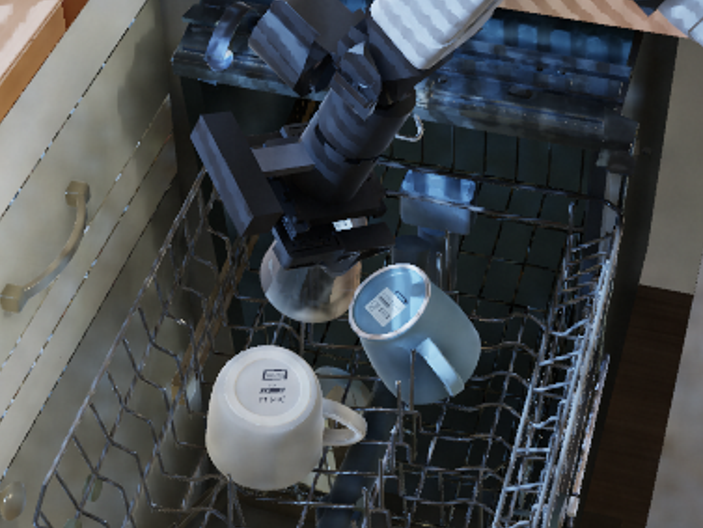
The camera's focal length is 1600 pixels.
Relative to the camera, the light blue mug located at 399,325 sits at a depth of 1.29 m.
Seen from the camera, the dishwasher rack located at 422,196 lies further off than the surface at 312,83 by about 0.25 m.
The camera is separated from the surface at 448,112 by 1.27 m.
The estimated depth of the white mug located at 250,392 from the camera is 1.28 m.
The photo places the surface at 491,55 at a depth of 1.31 m.
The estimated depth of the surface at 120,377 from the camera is 1.55 m.
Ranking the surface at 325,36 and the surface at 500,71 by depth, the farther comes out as the surface at 500,71.
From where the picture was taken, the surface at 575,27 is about 1.33 m away.
